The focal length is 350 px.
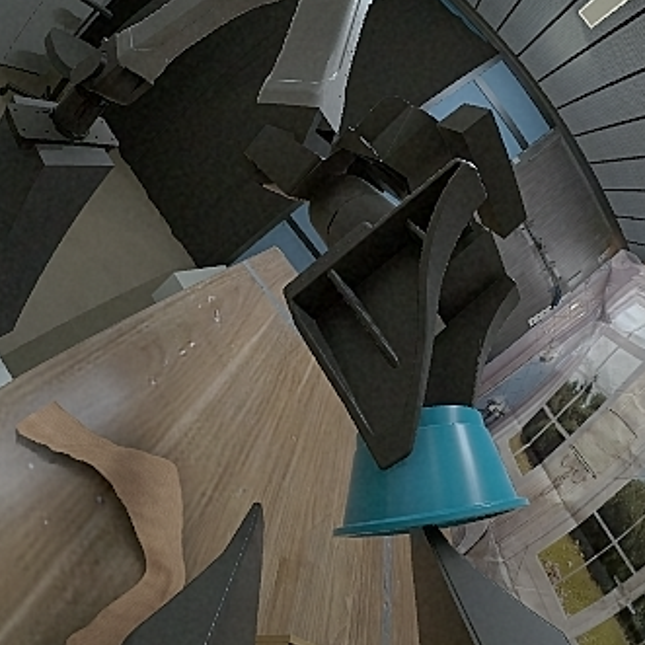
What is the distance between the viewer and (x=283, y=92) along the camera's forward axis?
216mm

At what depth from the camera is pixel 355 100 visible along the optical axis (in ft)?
5.284

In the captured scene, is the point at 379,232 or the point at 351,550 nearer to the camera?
the point at 379,232

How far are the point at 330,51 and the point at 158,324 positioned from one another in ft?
1.029

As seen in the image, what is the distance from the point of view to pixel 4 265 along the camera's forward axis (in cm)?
37.2

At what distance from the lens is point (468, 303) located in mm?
194

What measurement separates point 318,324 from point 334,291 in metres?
0.016

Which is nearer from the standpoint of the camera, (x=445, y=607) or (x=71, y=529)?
(x=445, y=607)

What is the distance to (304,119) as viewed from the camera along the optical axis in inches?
8.54

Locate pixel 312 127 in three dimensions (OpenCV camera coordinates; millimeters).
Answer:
(-7, -138, 220)

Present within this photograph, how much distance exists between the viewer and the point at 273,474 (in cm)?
36.7

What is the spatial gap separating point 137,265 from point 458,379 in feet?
5.851

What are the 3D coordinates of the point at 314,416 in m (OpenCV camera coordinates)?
(-0.012, 0.144, 0.521)

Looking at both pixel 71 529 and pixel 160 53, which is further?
pixel 160 53

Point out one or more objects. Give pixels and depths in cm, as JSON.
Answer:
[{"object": "blue cup", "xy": [384, 503], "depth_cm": 10.1}]

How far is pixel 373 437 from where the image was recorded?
0.114 meters

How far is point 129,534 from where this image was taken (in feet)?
0.632

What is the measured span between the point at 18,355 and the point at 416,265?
4.080 feet
